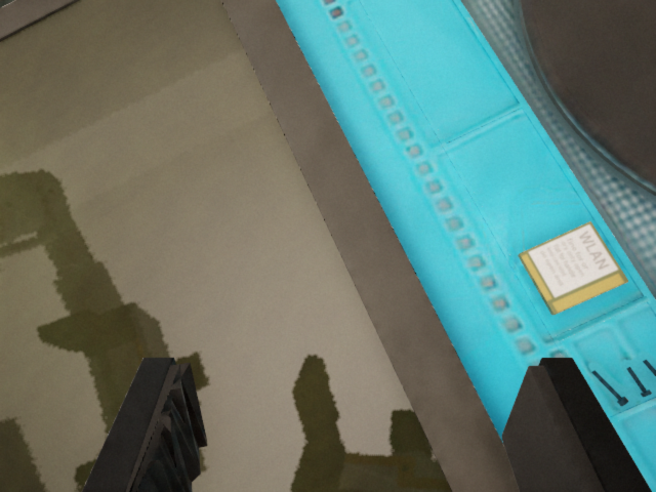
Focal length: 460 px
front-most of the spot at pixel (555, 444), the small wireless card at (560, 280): The spot at pixel (555, 444).
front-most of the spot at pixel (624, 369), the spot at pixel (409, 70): The spot at pixel (624, 369).
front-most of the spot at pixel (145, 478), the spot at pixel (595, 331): The spot at pixel (145, 478).
